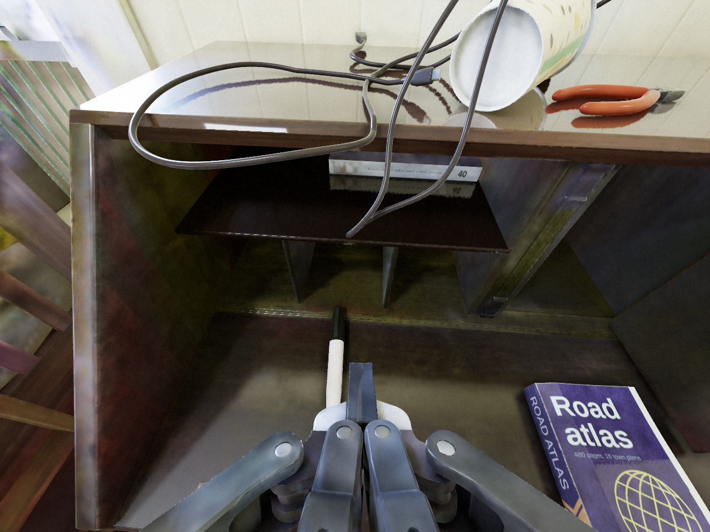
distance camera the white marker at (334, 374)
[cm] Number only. 30.6
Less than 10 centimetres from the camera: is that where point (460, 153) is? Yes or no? no
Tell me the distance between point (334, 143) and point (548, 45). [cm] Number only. 14.8
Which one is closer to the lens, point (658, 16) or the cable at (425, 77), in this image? cable at (425, 77)
